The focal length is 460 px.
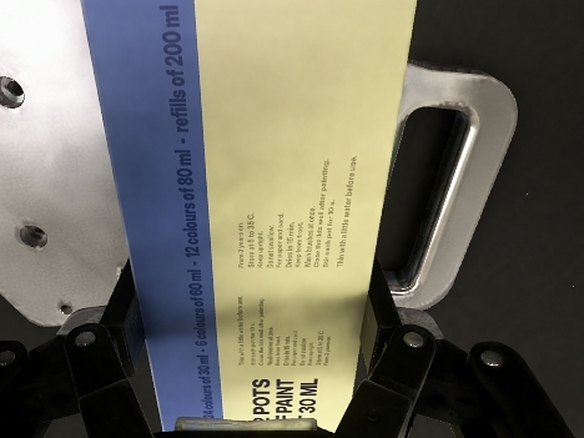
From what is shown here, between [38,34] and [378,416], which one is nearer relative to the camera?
[378,416]

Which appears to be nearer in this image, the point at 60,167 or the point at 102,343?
the point at 102,343

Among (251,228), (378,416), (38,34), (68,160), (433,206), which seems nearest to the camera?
(378,416)

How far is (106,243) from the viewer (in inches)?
8.63

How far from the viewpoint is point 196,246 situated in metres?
0.129

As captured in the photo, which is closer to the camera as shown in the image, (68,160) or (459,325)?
(68,160)

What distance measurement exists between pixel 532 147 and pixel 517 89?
0.105ft

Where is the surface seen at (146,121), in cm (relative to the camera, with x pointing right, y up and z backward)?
(-3.5, 2.4, -10.9)

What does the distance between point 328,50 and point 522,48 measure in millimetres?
140

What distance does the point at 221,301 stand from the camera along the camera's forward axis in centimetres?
14.1

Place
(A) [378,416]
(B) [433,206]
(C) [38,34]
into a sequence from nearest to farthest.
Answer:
(A) [378,416] < (C) [38,34] < (B) [433,206]

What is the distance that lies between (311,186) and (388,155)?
0.021 metres

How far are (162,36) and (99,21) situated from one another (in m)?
0.014

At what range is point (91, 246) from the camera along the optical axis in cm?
22.0

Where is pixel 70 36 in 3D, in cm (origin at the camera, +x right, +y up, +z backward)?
(-8.5, 7.0, -17.1)

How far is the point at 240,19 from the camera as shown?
0.322ft

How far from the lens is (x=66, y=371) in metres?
0.114

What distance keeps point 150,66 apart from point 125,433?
0.079 meters

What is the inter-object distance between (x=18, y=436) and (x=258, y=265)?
7.7 centimetres

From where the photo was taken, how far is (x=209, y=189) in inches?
4.71

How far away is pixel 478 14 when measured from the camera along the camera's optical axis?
0.638 feet

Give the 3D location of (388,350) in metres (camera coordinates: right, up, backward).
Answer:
(0.025, -0.033, -0.118)

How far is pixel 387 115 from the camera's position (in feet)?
0.366
